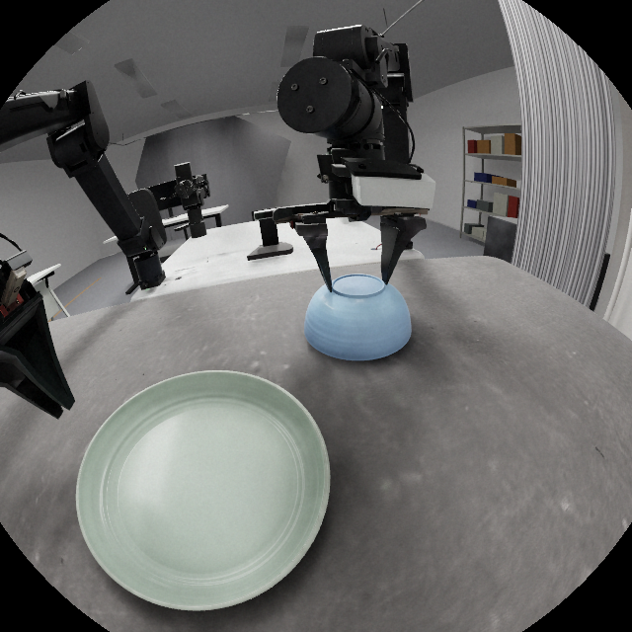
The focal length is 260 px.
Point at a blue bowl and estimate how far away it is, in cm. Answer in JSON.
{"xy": [377, 309], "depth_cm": 26.0}
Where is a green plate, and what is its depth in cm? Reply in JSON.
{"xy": [245, 483], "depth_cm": 15.1}
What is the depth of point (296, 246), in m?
0.66
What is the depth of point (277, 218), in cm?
22.8
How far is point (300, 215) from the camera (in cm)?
22.3
